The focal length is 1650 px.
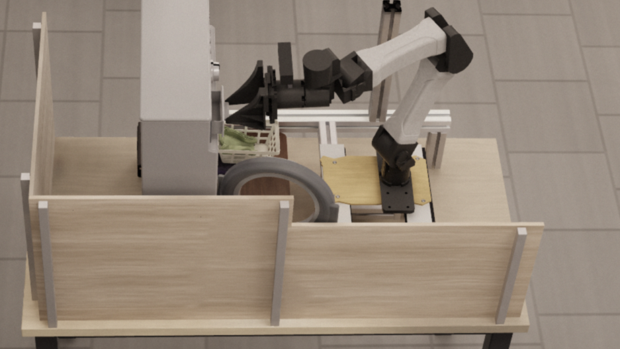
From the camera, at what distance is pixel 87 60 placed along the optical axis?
5.100m

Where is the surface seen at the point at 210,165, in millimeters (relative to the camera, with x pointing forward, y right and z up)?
(3268, -197, 17)

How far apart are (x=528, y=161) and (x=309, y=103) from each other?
1853mm

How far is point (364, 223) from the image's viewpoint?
3.381 meters

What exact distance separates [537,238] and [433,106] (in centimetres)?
166.7

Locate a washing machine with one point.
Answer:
(163, 65)

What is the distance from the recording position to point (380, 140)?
3.497m

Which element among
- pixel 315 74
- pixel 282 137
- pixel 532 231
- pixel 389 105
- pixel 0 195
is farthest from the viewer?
pixel 389 105

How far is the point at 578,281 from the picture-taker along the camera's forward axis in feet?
15.230

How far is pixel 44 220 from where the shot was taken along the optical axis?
3.275 metres

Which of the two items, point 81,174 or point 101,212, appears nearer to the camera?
point 101,212

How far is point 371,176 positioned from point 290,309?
0.341 meters

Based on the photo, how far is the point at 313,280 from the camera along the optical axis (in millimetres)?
3502

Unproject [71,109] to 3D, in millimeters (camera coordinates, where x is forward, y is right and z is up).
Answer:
(4956, -717, 195)

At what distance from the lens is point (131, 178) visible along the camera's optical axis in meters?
3.840

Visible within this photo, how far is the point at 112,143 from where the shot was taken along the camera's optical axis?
3.910 meters

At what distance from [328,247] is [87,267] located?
1.650 ft
